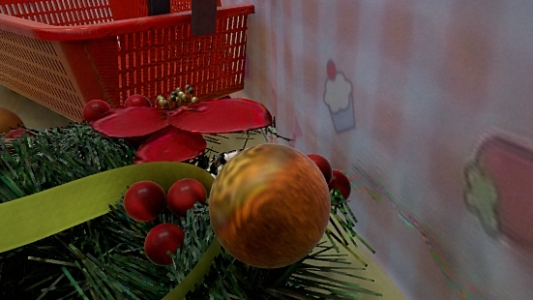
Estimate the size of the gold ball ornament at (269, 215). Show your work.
True size ≈ 3.6 cm
Edges: (269, 143), (269, 268)
Apparent size = 268 - 143 = 125 px
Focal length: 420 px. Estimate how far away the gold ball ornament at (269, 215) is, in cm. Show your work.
Distance = focal length × true size / apparent size = 420 × 3.6 / 125 = 12.1 cm
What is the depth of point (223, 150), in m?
0.37
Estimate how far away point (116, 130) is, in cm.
21.8
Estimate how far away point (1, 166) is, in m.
0.18
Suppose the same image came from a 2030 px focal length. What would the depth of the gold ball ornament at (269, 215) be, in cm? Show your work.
Distance = focal length × true size / apparent size = 2030 × 3.6 / 125 = 58.5 cm
